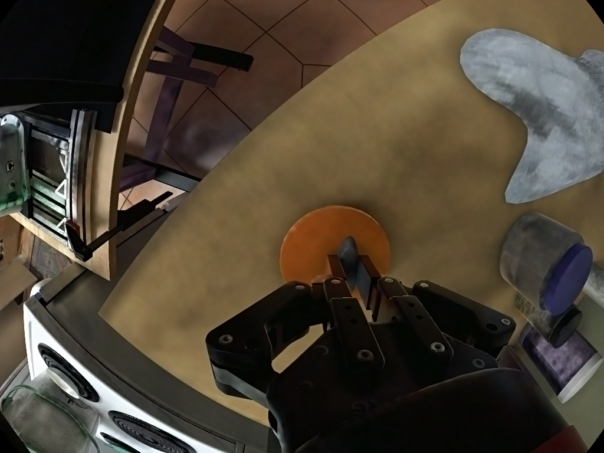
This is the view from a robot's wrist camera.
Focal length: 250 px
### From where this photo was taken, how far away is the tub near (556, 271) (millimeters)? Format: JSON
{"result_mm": 128}

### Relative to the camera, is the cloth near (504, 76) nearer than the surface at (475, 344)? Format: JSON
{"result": false}

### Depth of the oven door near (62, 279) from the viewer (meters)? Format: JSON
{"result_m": 0.347}

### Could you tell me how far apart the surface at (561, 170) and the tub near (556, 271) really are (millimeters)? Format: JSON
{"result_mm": 108}

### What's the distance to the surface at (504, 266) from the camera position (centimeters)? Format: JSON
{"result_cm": 19.4}

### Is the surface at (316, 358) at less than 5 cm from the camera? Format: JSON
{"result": false}

